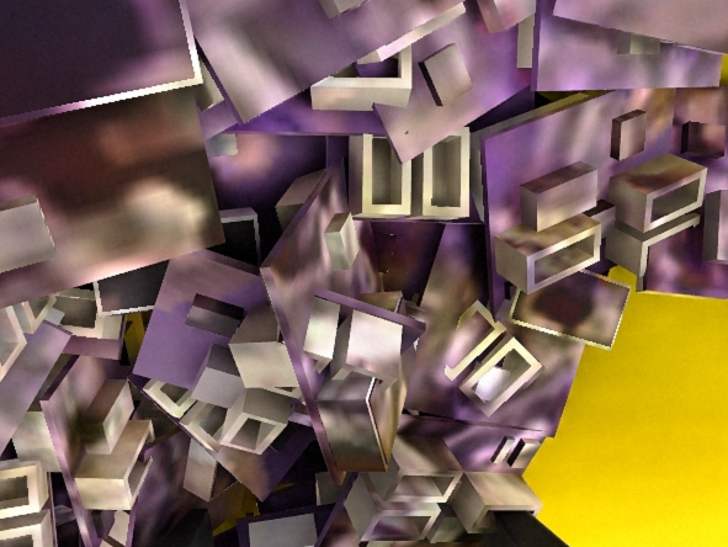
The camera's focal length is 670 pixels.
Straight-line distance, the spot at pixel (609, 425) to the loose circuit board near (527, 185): 0.07 m.
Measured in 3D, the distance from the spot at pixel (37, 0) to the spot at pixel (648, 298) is 0.10 m.
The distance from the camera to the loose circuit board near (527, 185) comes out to 0.08 m.
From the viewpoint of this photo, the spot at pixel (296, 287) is 0.06 m away.
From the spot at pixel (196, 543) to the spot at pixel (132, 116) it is 0.07 m.
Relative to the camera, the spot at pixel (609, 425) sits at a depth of 0.12 m.
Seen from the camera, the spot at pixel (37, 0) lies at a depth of 0.04 m.
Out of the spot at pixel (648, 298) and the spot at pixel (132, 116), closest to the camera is the spot at pixel (132, 116).
